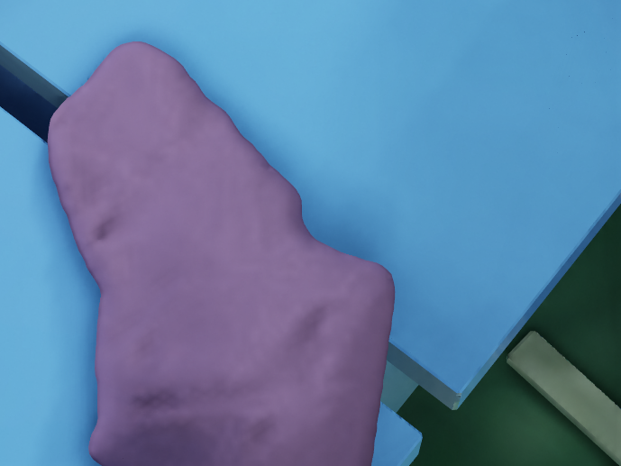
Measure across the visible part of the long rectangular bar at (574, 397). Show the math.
Real size ~ 2.6 cm
Opposite edges: (561, 412), (590, 381)
Size in the image = sqrt((590 - 561)**2 + (412 - 381)**2) = 42 px
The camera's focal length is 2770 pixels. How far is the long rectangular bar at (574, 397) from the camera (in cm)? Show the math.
Depth = focal length * real size / size in the image = 2770 * 2.6 / 42 = 171.5 cm
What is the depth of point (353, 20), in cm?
97.8
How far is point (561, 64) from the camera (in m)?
0.973
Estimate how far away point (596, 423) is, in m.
1.694
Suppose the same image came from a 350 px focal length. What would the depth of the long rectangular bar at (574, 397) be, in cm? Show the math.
Depth = focal length * real size / size in the image = 350 * 2.6 / 42 = 21.7 cm
